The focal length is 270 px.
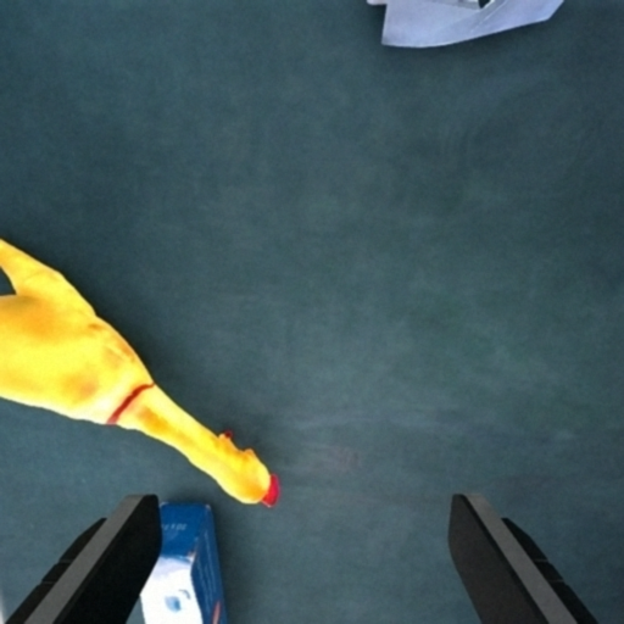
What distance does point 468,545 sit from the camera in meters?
0.071

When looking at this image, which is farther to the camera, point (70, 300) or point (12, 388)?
point (70, 300)

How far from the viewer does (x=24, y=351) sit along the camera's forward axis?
165 millimetres

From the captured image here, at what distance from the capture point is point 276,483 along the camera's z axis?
0.227 m

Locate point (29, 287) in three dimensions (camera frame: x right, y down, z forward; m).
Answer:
(-0.192, -0.017, 0.187)

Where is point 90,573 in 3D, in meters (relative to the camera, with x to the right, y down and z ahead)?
(-0.046, 0.054, 0.057)

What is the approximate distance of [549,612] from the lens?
0.050 metres

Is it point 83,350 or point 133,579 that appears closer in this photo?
point 133,579

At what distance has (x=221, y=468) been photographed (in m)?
0.211

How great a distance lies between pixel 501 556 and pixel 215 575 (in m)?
0.334

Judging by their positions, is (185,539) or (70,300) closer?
(70,300)

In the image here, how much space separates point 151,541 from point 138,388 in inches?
5.85

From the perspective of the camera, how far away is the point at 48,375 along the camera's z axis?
0.561 feet

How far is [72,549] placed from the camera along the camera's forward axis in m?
0.065

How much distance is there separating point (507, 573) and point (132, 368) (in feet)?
0.739

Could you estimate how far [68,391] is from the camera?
17.7cm

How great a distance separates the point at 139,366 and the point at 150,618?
23.5cm
